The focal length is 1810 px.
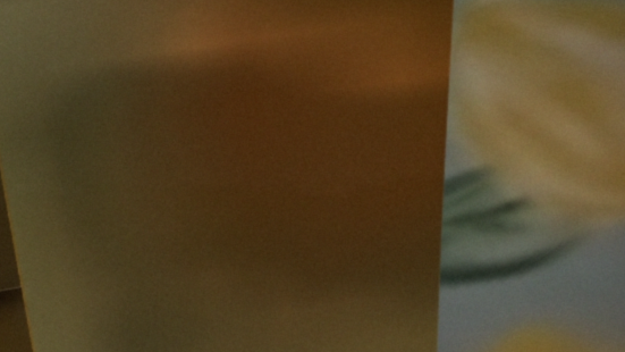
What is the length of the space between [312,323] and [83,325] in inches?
1.38

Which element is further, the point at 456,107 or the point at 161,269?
the point at 456,107

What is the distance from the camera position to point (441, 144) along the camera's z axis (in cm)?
25.6

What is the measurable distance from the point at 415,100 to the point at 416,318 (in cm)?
4.4

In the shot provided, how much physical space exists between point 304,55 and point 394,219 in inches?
1.39

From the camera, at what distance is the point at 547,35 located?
424 mm

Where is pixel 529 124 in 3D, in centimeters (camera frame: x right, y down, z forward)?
(4.8, -1.1, 39.9)

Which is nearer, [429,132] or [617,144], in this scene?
[429,132]

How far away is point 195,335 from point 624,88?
170 mm

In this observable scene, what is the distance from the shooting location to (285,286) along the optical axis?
0.269 meters

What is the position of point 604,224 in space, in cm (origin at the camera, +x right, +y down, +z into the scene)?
(6.1, 1.0, 37.7)

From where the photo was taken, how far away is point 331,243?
0.870 ft

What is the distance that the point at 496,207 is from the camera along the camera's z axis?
0.382 metres

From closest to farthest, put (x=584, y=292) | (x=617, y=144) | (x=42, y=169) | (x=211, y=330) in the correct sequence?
1. (x=42, y=169)
2. (x=211, y=330)
3. (x=584, y=292)
4. (x=617, y=144)

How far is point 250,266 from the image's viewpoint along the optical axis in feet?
0.868

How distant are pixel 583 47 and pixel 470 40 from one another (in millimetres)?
26

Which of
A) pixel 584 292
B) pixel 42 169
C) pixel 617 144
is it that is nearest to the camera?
pixel 42 169

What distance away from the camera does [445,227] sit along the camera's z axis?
377mm

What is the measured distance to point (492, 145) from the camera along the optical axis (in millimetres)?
394

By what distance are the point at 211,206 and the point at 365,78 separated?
0.096ft

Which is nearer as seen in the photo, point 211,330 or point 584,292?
point 211,330

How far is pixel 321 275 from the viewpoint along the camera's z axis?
0.269m

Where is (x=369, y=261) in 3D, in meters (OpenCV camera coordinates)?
(0.008, 0.013, 0.269)
